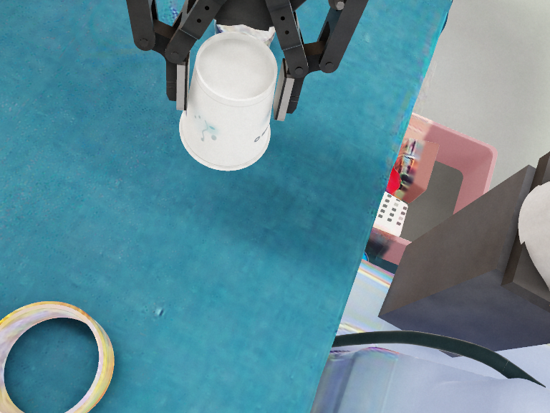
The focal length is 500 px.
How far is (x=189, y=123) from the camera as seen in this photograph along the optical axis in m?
0.360

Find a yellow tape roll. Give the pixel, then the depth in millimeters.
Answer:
(21, 315), 374 millimeters

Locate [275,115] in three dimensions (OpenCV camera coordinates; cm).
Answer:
(0.0, -6.3, 34.1)

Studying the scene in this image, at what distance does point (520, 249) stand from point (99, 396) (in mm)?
419

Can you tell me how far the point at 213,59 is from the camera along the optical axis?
323mm

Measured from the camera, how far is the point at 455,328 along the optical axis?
705mm

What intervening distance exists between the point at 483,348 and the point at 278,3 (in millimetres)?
395

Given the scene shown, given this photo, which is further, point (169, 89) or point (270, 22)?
point (169, 89)

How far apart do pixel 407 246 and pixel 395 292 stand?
0.104 metres

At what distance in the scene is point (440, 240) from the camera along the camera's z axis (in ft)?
2.365

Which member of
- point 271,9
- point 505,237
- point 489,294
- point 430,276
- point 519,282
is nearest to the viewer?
point 271,9

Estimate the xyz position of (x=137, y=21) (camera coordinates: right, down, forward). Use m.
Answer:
(-0.078, -0.105, 0.282)

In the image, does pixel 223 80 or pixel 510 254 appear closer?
pixel 223 80

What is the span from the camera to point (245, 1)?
0.908 feet

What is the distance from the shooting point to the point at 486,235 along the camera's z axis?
577mm

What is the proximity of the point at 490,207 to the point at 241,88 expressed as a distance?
1.361 feet

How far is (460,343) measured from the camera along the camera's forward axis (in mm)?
511

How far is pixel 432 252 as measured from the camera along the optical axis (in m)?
0.723
